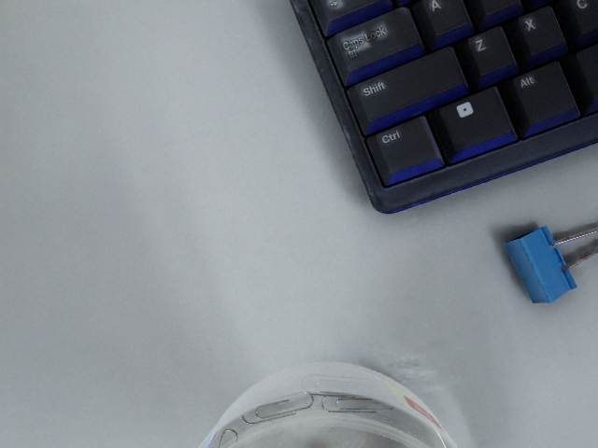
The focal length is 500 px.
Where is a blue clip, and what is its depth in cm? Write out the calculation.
Location: (530, 246)
Edges: (546, 225), (576, 288)
Apparent size = √((576 - 546)² + (288 - 225)²) = 70 px
Physical size ≈ 2.6 cm
Depth = focal length · physical size / apparent size = 500 · 2.6 / 70 = 18.6 cm
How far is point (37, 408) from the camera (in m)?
0.201
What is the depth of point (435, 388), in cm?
19.3
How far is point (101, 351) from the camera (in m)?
0.202
